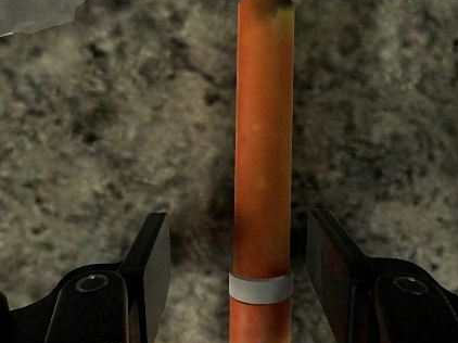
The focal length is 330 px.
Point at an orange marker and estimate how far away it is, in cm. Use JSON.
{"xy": [252, 249], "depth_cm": 9.3}
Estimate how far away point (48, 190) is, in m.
0.107
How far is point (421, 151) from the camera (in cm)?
11.6
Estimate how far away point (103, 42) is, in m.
0.107
